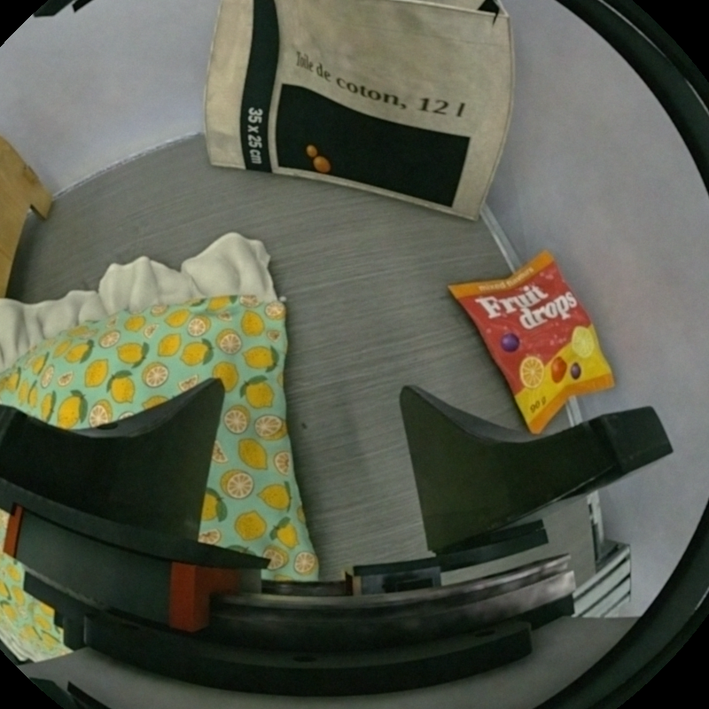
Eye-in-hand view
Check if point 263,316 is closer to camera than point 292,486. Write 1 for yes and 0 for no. 0
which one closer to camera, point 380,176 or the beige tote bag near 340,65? The beige tote bag near 340,65
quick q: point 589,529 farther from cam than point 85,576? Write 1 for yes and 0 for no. 1
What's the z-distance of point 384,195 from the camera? 32.6 centimetres
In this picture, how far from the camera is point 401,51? 13.5 centimetres
